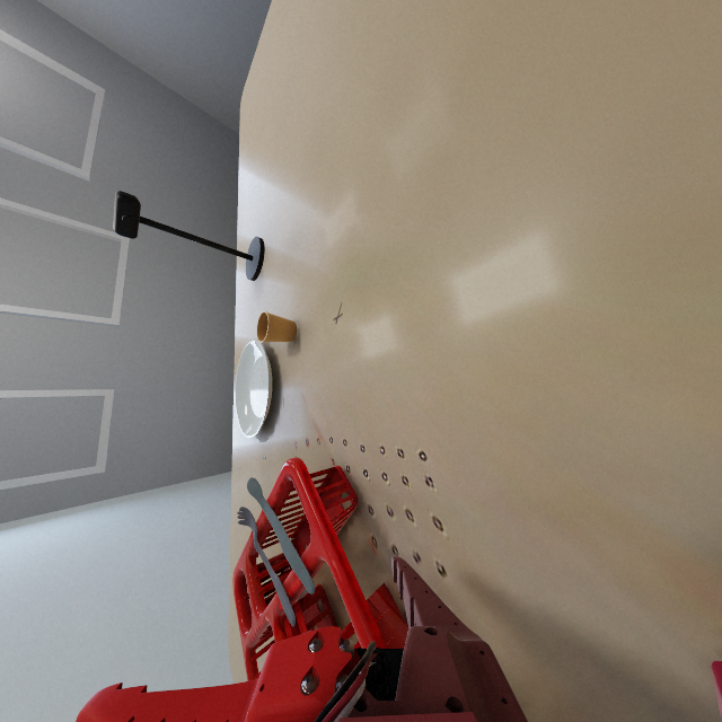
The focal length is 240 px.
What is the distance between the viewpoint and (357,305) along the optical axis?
28.0 centimetres

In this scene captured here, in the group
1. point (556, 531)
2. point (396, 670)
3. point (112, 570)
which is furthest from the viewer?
point (112, 570)

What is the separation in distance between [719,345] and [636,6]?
0.610ft

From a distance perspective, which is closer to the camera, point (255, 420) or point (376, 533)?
point (376, 533)

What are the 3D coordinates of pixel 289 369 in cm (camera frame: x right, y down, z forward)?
(-12.1, 1.4, 39.9)

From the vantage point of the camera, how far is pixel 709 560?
0.328 ft

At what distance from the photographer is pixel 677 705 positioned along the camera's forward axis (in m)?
0.103

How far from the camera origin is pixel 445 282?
0.650 feet

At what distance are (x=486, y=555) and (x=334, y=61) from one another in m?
0.633

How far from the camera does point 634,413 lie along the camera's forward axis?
0.386 feet

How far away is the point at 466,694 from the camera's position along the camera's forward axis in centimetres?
6.4

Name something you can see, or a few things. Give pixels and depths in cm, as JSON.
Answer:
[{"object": "white plate", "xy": [254, 362], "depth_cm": 51.5}, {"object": "grey utensil", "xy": [256, 486], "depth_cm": 28.3}, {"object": "red dish rack", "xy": [327, 545], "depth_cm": 18.6}, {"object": "grey cutlery", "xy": [290, 616], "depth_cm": 21.0}]

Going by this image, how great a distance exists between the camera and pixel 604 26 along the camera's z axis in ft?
0.445

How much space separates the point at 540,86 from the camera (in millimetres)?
157

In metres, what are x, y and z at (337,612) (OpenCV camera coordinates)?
(-0.026, 0.286, 0.269)

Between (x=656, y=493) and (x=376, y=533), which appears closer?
(x=656, y=493)

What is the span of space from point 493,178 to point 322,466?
0.341 m

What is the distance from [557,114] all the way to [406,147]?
13.5cm
